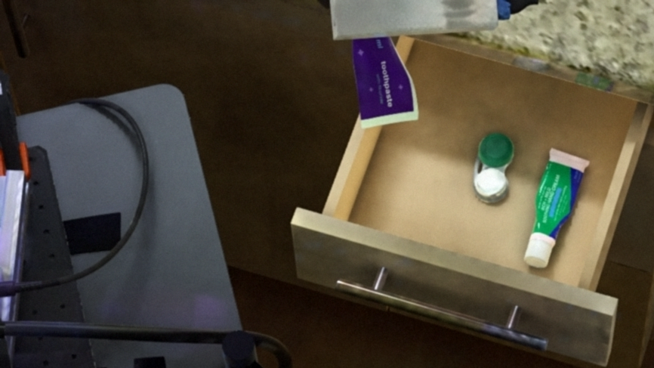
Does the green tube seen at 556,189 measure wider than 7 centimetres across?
no
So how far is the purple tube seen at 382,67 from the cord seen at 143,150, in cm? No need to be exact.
around 28 centimetres
